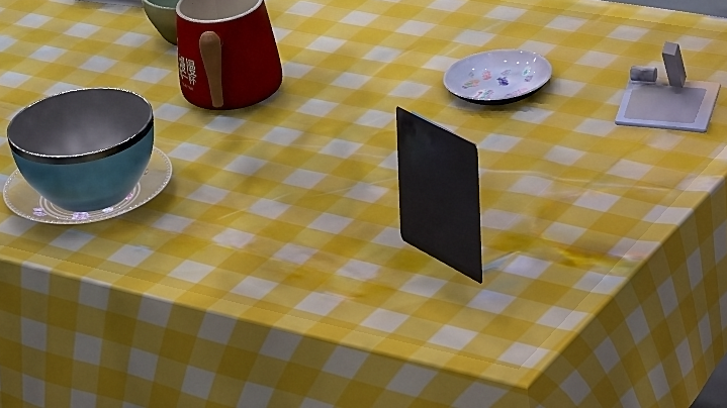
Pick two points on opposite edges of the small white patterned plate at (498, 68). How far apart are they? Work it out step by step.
Actual span ≈ 9.4 cm
Edge pixels: (443, 77), (550, 77)
Apparent span = 550 - 443 = 107 px
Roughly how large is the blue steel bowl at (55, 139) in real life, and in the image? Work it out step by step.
Actual span ≈ 11.6 cm
Edge pixels: (11, 149), (152, 149)
Apparent span = 152 - 11 = 141 px
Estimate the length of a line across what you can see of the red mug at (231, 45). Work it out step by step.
Actual span ≈ 8.5 cm
Edge pixels: (178, 53), (274, 39)
Apparent span = √((274 - 178)² + (53 - 39)²) = 97 px
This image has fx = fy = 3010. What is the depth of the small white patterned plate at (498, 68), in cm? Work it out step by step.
Distance = focal length × actual span / apparent span = 3010 × 9.4 / 107 = 264.4 cm
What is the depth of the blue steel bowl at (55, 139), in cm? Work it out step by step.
Distance = focal length × actual span / apparent span = 3010 × 11.6 / 141 = 247.6 cm
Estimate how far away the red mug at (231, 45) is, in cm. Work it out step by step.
Distance = focal length × actual span / apparent span = 3010 × 8.5 / 97 = 263.8 cm
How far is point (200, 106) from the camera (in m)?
2.628
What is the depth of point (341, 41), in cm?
271.6
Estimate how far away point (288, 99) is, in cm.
262.8
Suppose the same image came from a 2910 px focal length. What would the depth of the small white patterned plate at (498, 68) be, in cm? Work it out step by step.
Distance = focal length × actual span / apparent span = 2910 × 9.4 / 107 = 255.6 cm
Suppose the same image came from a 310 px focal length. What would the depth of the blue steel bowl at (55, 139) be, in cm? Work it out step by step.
Distance = focal length × actual span / apparent span = 310 × 11.6 / 141 = 25.5 cm
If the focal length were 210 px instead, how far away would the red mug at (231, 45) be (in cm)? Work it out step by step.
Distance = focal length × actual span / apparent span = 210 × 8.5 / 97 = 18.4 cm
